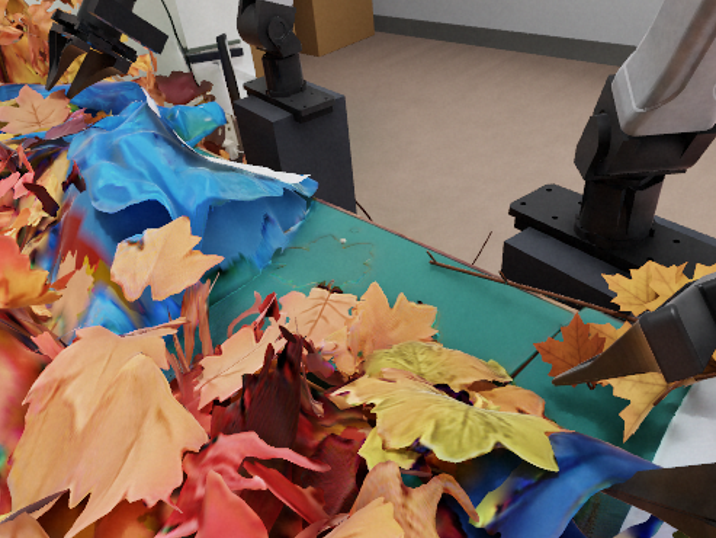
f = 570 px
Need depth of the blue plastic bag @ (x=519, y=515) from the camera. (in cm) 26.5 cm
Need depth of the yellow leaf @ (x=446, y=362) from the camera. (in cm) 41.3 cm
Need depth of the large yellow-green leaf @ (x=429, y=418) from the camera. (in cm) 30.7 cm
